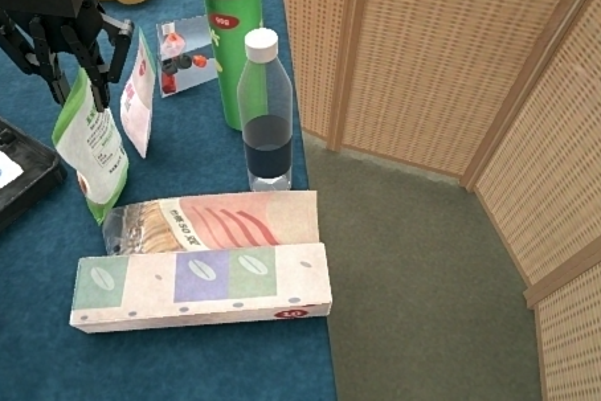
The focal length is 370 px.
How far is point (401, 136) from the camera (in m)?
1.351
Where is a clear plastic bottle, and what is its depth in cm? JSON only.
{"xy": [261, 152], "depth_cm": 42.8}
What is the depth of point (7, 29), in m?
0.346
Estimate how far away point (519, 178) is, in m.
1.126
